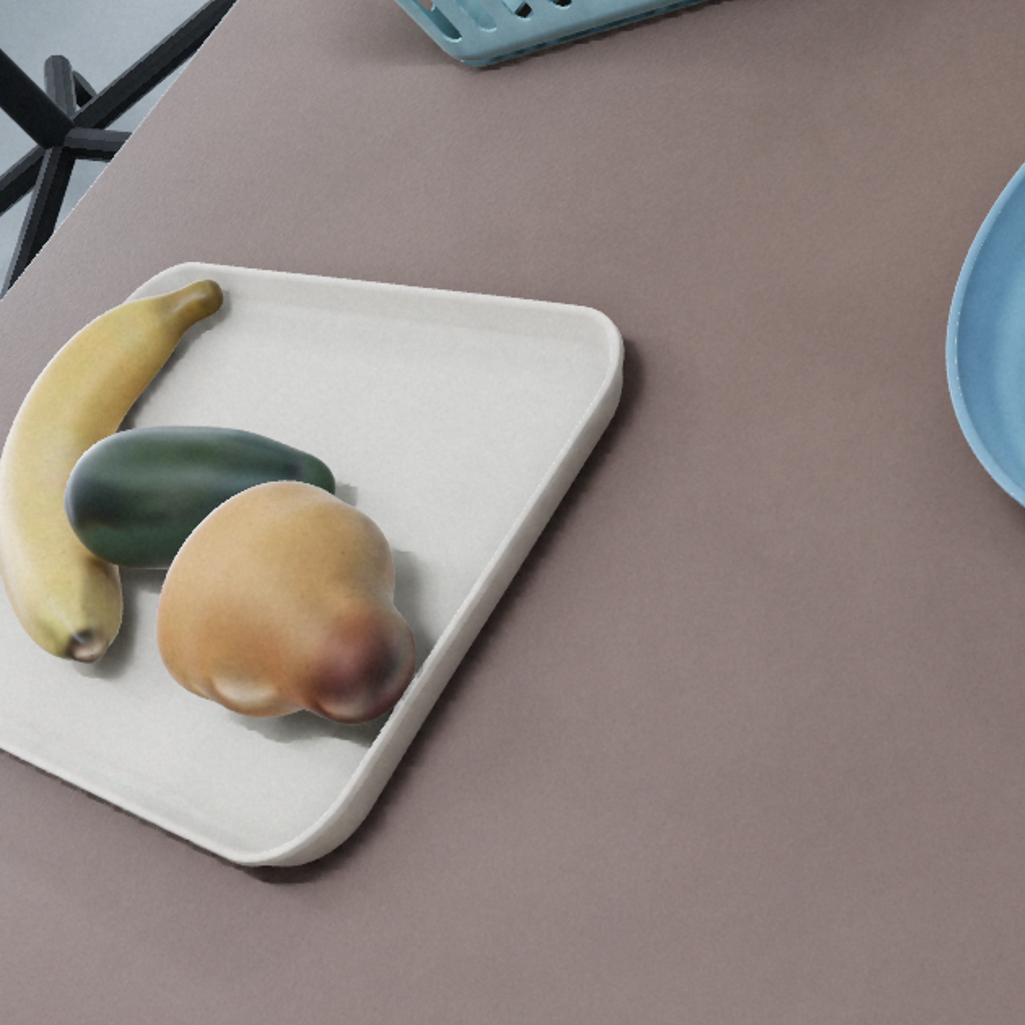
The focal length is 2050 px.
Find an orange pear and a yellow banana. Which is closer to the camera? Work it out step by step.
Orange pear: at (313, 604), depth ≈ 63.1 cm
Yellow banana: at (69, 422), depth ≈ 81.8 cm
Comparison: 63.1 < 81.8
Closer to the camera: orange pear
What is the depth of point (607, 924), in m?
0.564
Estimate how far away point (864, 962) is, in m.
0.511
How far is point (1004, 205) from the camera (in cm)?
59.2
